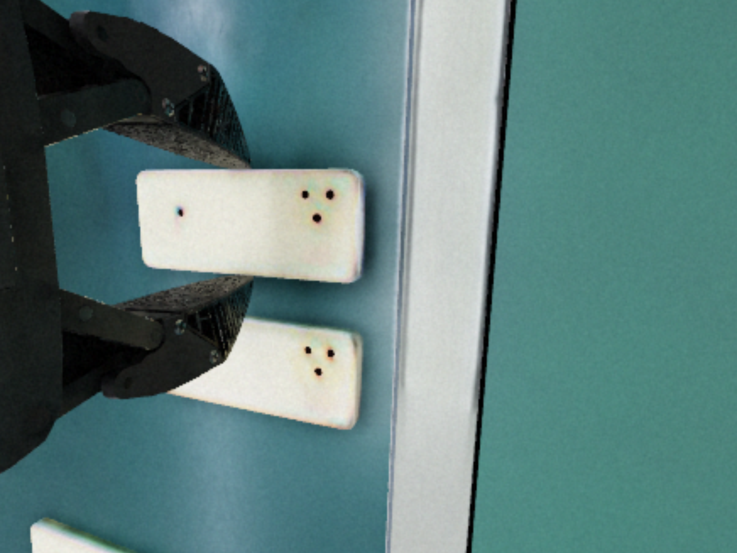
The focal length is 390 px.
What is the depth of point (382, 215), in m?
0.18
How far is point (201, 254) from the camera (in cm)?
19.5
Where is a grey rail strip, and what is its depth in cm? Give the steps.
Location: (431, 315)
Opposite edges: (402, 288), (486, 295)
Size in the image = sqrt((486 - 402)**2 + (295 - 288)**2) = 84 px
Real size ~ 3.8 cm
Depth = focal length * real size / size in the image = 390 * 3.8 / 84 = 17.6 cm
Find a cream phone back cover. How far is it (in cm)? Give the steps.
Location: (325, 215)
Opposite edges: (251, 169), (251, 275)
Size in the image = 275 - 169 = 106 px
Real size ~ 4.9 cm
Depth = focal length * real size / size in the image = 390 * 4.9 / 106 = 18.0 cm
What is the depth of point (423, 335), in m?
0.18
